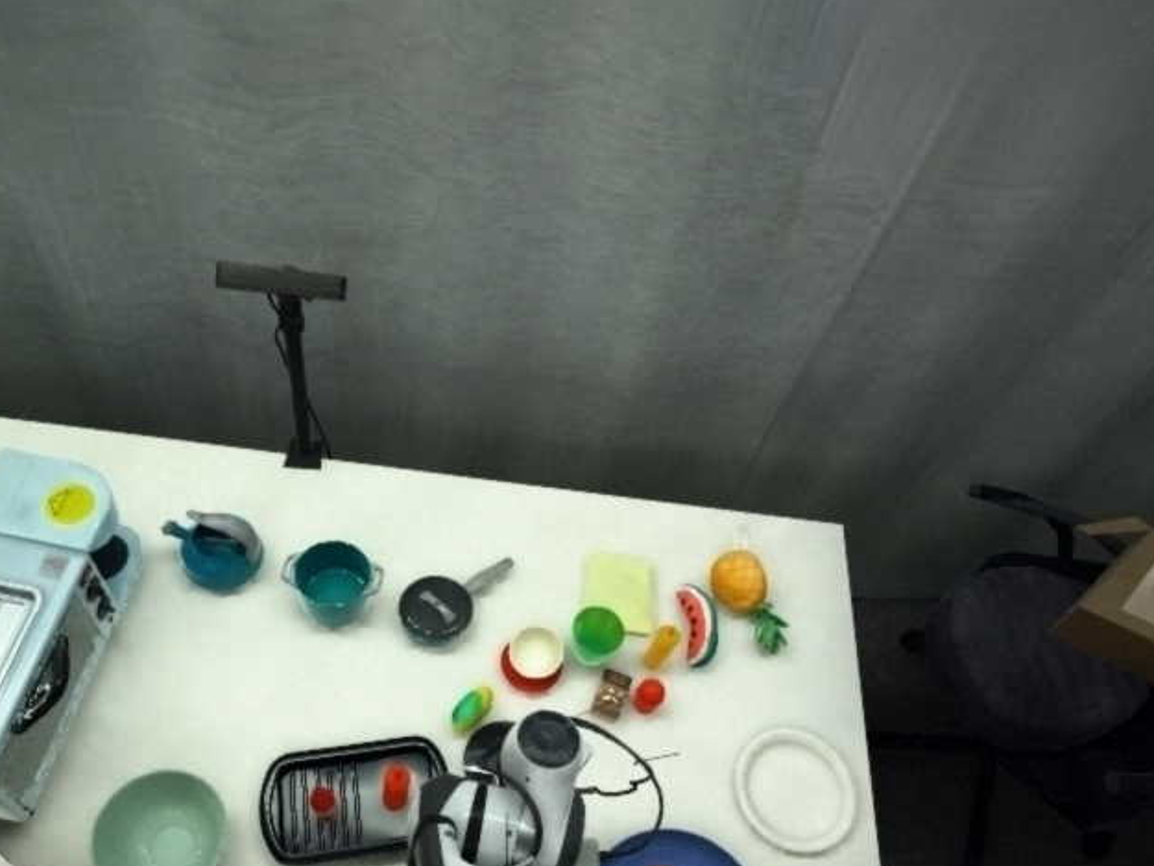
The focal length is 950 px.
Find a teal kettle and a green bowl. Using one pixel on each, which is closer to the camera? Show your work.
Teal kettle: pixel (216, 551), depth ≈ 149.9 cm
Green bowl: pixel (150, 818), depth ≈ 126.4 cm
Depths: 126.4 < 149.9
Closer: green bowl
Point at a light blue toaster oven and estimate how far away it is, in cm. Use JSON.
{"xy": [30, 497], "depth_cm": 128.2}
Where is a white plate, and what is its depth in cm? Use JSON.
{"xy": [793, 763], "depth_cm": 141.1}
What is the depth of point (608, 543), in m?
1.581
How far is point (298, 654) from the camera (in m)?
1.426
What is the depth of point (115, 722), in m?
1.346
